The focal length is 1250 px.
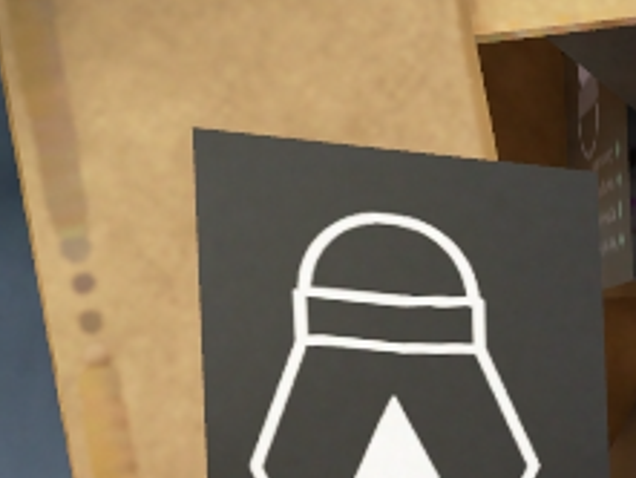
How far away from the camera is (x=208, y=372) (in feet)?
0.743

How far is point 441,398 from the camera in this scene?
0.739 ft

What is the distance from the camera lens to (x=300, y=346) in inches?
8.93

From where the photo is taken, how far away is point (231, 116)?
0.305 m

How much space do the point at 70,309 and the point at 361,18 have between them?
9.9 centimetres

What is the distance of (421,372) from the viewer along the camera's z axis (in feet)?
0.740

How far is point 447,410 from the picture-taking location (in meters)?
0.225

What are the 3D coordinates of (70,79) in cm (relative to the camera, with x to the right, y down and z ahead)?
(-5.9, -3.8, 30.5)

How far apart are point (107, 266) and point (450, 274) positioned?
104mm

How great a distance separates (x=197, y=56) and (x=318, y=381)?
111mm

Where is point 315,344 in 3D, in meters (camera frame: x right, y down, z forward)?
(0.000, 0.019, 0.227)

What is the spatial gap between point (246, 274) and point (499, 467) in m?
0.058

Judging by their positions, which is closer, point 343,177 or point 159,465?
point 343,177

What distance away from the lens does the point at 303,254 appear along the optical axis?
0.228m

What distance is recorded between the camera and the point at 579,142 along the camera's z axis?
55.9cm

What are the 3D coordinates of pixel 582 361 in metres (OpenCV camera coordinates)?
(0.048, 0.022, 0.225)

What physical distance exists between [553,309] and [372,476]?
4.5cm

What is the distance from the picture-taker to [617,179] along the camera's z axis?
49.8 centimetres

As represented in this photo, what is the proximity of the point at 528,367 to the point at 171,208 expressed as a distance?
11.0 centimetres
